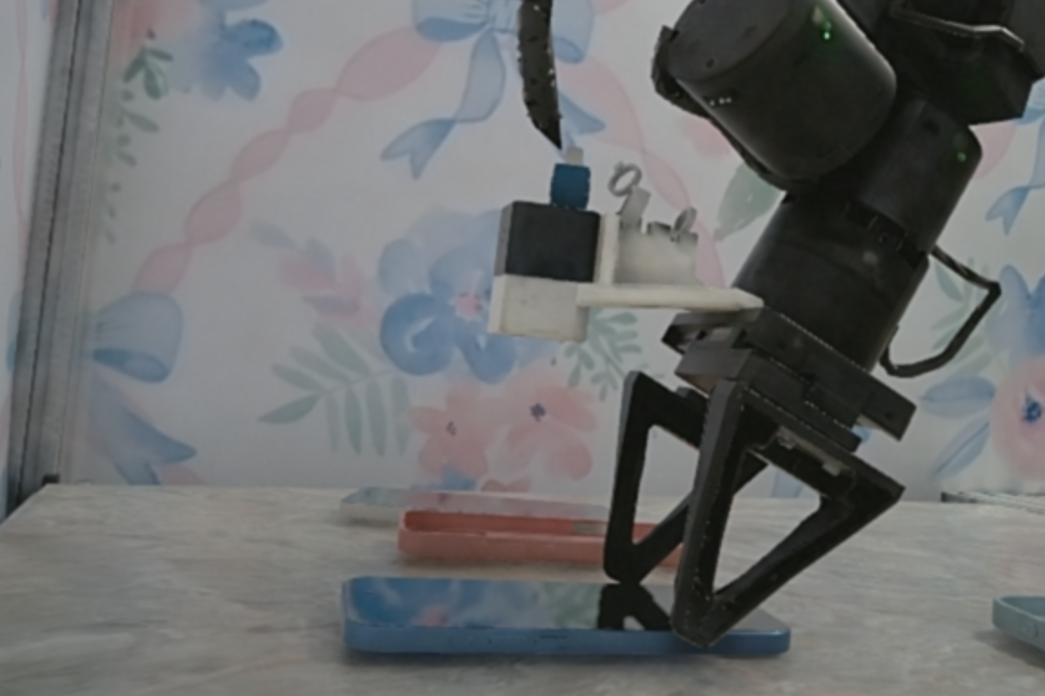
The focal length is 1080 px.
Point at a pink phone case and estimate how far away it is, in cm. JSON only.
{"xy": [567, 549], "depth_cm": 49.3}
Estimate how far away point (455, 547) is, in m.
0.481
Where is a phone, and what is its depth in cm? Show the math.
Position in the image: (620, 607)
Endpoints: (340, 613), (777, 618)
Span in the image = √((777 − 340)² + (618 − 613)²) = 437 px
True span ≈ 14.7 cm
Distance = focal length × true span / span in the image = 1080 × 14.7 / 437 = 36.3 cm
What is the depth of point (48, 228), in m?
0.693
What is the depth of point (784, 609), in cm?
43.6
